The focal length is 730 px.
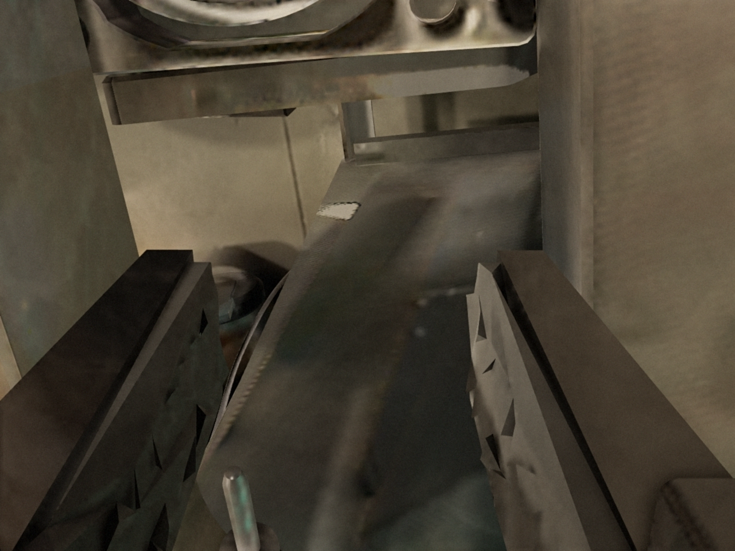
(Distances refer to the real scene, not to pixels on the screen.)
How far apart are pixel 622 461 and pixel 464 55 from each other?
7.06 inches

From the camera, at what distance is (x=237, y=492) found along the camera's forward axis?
0.131 m

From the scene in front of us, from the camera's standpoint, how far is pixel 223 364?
71mm

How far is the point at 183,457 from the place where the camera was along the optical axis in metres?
0.056

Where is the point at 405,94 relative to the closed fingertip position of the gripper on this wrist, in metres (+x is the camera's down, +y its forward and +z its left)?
(-0.057, 0.138, -0.013)

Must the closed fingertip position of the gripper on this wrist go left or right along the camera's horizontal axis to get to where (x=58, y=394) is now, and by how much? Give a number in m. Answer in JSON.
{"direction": "left", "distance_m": 0.017}

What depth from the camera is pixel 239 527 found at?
139 millimetres

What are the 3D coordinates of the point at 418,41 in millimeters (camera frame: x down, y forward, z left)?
(-54, 170, -12)

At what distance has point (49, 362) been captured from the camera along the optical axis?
0.164ft

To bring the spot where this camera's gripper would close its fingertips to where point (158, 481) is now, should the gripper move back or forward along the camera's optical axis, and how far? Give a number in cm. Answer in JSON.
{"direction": "back", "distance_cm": 2.2}

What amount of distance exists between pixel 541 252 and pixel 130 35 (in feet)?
0.465

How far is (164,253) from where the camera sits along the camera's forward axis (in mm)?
69

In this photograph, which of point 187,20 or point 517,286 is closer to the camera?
point 517,286

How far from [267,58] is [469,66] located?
0.200 feet

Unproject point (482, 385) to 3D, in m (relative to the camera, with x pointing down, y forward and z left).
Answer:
(0.010, 0.064, -0.010)

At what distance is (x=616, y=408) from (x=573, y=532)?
1.0 centimetres

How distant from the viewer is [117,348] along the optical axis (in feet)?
0.170

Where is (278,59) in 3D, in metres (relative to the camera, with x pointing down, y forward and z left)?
(-0.052, 0.175, 0.021)

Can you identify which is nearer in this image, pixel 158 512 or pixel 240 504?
pixel 158 512

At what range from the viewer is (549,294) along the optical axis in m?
0.061

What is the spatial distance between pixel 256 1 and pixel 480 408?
13.4 cm

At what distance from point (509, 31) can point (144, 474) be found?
0.146 meters

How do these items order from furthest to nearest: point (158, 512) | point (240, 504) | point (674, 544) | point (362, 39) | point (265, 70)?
point (265, 70) > point (362, 39) > point (240, 504) > point (158, 512) > point (674, 544)

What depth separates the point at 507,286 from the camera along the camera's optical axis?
0.065 m

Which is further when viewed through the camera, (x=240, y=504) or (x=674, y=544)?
(x=240, y=504)

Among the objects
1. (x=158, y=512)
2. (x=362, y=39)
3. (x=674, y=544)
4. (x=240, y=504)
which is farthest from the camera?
(x=362, y=39)

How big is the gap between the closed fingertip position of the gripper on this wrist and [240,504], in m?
0.075
